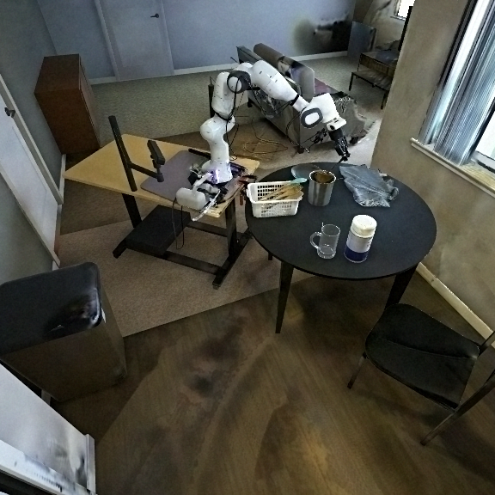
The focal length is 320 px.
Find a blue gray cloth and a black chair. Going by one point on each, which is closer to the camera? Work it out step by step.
Blue gray cloth: pixel (366, 180), depth ≈ 207.7 cm
Black chair: pixel (448, 357), depth ≈ 158.4 cm
Compare the depths: 158.4 < 207.7
Closer: black chair
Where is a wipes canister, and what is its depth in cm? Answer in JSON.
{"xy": [357, 246], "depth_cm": 150.8}
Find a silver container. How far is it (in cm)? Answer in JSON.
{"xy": [316, 190], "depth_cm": 183.2}
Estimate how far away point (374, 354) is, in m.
1.595
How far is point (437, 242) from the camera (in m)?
2.299
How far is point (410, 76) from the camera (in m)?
2.162
